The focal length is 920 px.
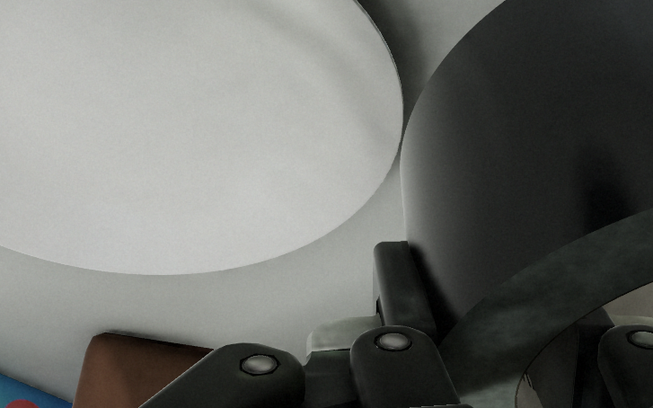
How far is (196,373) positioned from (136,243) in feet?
0.560

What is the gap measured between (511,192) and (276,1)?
97 millimetres

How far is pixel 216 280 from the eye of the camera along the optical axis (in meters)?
0.324

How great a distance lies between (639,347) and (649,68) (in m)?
0.037

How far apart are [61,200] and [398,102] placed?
0.360 ft

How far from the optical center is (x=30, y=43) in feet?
0.734

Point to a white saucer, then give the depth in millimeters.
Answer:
(101, 122), 248 millimeters

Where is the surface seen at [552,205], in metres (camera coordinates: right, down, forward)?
(0.030, 0.000, 0.123)

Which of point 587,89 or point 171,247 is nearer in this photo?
point 587,89

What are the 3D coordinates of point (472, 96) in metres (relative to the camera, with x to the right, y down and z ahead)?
(0.023, -0.017, 0.145)

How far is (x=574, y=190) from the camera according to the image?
0.397 feet

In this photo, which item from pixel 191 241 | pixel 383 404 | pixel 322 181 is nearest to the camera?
pixel 383 404

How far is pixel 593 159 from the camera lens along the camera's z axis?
0.121 m

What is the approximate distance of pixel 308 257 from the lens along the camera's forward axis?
12.27 inches

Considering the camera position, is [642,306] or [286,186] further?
[286,186]

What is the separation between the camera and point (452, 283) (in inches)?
5.38

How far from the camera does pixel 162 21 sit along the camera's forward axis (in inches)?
8.58

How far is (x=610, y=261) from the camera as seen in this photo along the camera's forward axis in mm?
121
